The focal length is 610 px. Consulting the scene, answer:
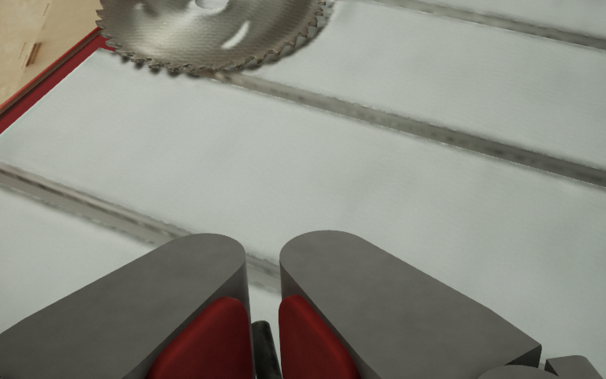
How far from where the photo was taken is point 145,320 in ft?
0.343

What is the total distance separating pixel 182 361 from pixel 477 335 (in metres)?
0.049

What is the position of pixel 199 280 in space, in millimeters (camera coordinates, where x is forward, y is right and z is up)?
(115, -20, -17)

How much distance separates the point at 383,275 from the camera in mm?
115

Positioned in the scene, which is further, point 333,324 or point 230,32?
point 230,32

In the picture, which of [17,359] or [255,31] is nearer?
[17,359]

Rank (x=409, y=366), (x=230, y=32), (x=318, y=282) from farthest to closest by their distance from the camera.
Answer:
(x=230, y=32) → (x=318, y=282) → (x=409, y=366)

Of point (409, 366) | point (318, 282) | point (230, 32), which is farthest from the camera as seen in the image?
point (230, 32)

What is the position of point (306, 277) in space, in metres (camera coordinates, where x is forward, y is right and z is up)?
(0.115, 0.001, -0.017)

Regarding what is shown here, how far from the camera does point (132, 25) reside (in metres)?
0.301

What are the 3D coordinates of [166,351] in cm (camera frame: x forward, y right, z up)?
(10.0, -2.2, -2.7)

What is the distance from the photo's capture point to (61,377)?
9.3 cm

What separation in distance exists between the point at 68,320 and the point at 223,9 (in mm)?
233

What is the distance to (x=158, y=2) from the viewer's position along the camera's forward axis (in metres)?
0.314

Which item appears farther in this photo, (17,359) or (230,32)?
(230,32)

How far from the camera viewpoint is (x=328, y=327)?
0.104m

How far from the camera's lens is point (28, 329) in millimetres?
103

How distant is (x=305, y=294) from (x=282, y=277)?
11 mm

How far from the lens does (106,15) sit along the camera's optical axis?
308 mm

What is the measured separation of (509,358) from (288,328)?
41mm

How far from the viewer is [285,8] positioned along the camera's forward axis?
1.008 ft
